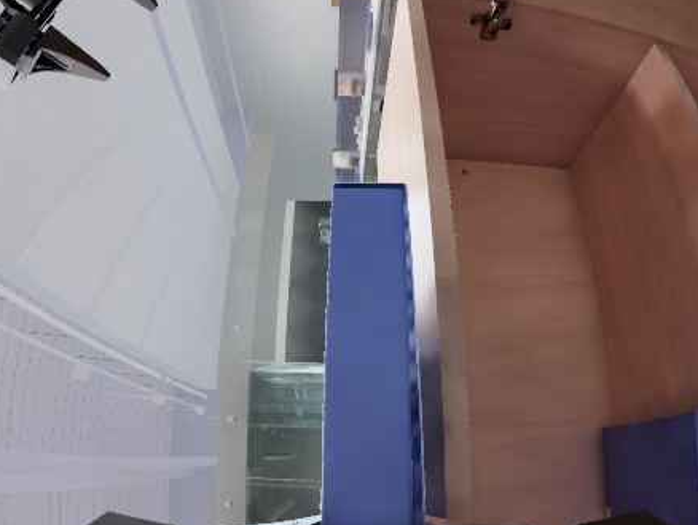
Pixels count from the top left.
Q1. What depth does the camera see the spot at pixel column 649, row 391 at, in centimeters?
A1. 54.9 centimeters

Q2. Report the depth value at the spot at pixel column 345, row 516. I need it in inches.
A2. 5.8 inches

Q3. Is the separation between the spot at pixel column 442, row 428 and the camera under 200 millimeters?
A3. no

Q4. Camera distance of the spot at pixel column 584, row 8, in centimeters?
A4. 48.2 centimeters

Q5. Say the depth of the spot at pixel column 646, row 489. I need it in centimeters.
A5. 47.3 centimeters

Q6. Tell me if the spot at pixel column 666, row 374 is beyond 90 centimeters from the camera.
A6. no

